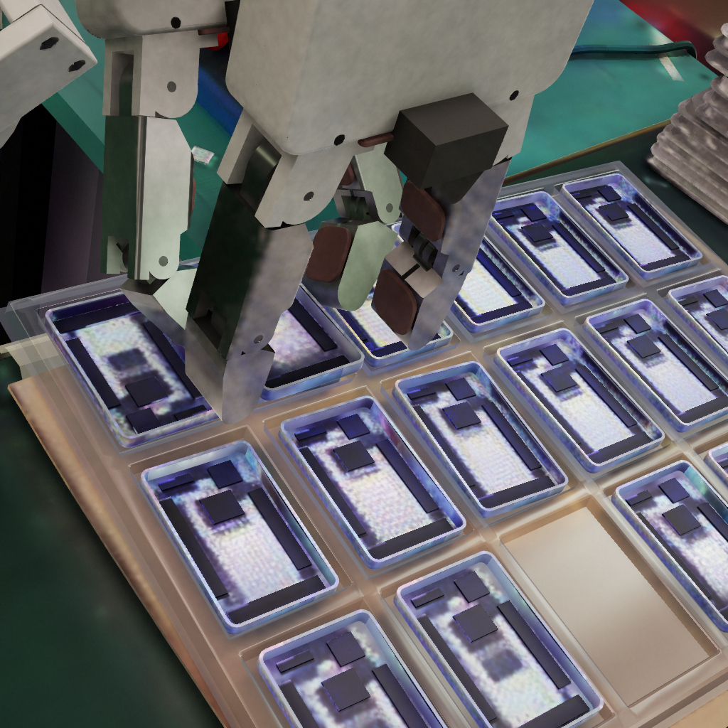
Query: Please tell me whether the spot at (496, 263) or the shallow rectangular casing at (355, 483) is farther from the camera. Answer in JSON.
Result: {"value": "spot at (496, 263)"}
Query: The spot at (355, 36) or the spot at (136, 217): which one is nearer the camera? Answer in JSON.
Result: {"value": "spot at (355, 36)"}
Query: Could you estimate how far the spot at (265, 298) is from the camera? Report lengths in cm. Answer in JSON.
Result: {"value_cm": 49.6}
